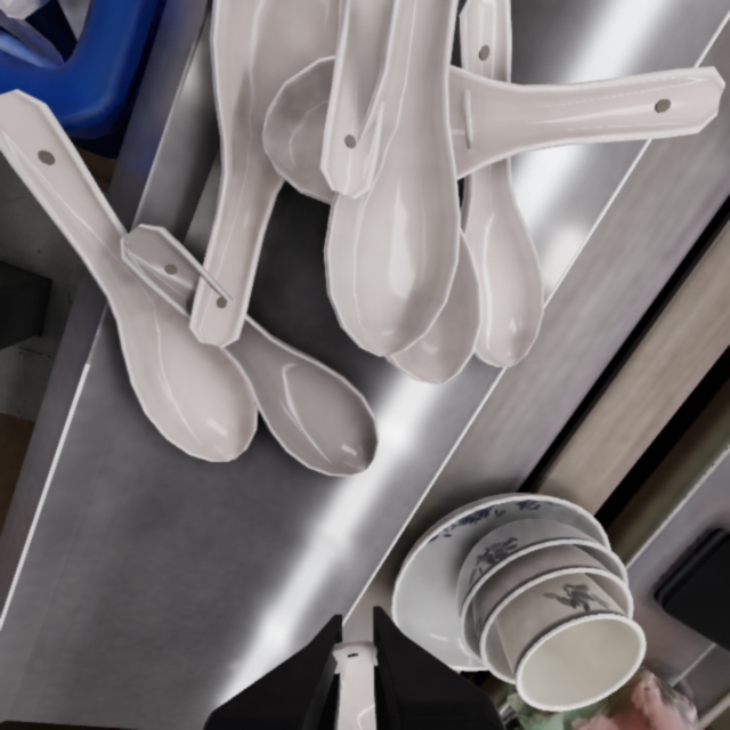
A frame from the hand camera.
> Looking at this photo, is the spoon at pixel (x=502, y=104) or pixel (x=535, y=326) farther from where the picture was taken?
pixel (x=535, y=326)
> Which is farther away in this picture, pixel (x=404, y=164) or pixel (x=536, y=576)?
pixel (x=536, y=576)
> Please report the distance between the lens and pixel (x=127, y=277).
approx. 129mm
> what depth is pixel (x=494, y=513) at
approx. 259mm
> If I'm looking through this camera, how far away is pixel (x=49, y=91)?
approx. 128mm
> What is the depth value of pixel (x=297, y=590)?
approx. 215mm
